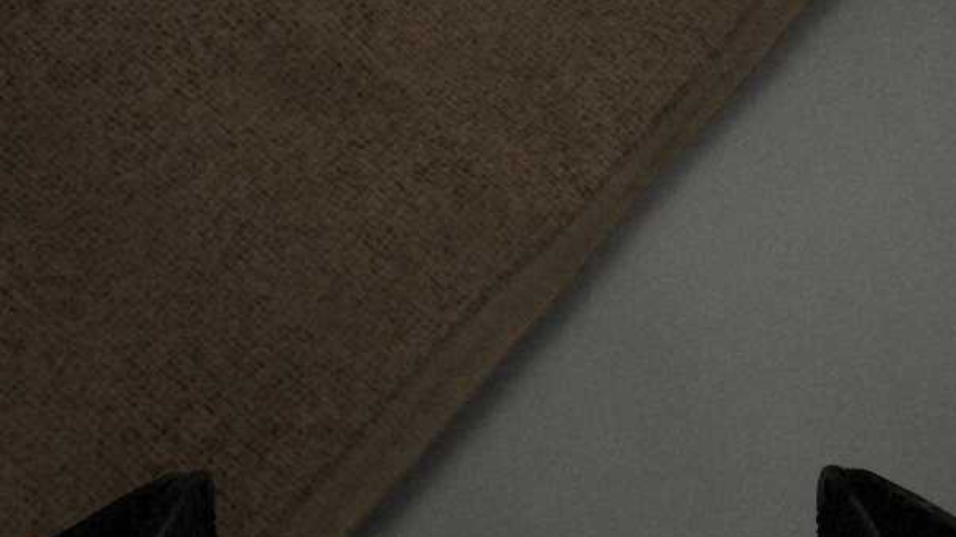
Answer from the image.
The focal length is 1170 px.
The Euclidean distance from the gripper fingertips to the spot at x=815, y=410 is 15.4 centimetres.
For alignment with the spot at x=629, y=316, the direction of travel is right.
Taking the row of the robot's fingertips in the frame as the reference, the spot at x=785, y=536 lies below it.
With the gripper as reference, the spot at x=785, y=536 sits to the right.
